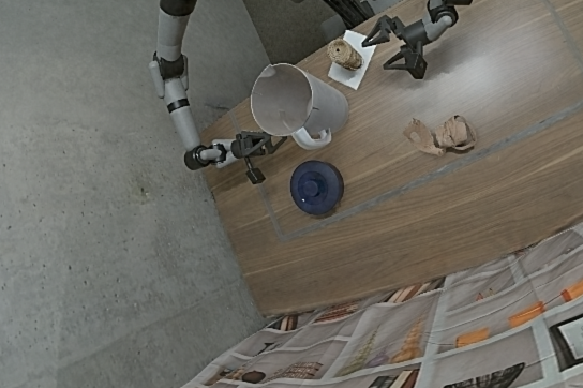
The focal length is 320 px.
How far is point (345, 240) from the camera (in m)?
0.920
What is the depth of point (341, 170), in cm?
90.1
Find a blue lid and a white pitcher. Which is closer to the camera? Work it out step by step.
Blue lid: at (317, 192), depth ~ 88.0 cm
White pitcher: at (284, 86), depth ~ 78.8 cm
Comparison: 78.8 < 88.0
Answer: white pitcher
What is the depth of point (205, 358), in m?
0.891
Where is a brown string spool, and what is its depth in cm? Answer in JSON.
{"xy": [355, 60], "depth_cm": 77.4}
